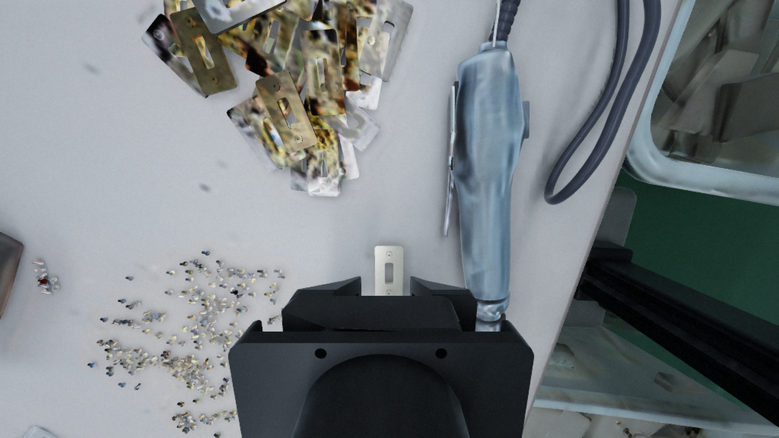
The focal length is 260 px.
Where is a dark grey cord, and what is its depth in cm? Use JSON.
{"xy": [621, 42], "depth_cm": 16.9}
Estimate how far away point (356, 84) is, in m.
0.170
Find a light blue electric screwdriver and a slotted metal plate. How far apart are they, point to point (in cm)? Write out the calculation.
Light blue electric screwdriver: pixel (483, 182), depth ≈ 16.0 cm
Slotted metal plate: pixel (321, 45), depth ≈ 15.5 cm
Offset in the image plane ≈ 12.9 cm
Depth offset = 16.0 − 15.5 = 0.5 cm
Total distance = √(offset in the image plane² + depth offset²) = √(12.9² + 0.5²) = 12.9 cm
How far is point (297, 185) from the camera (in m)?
0.189
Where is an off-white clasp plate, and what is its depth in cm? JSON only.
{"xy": [380, 258], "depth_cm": 20.5}
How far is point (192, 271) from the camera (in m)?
0.209
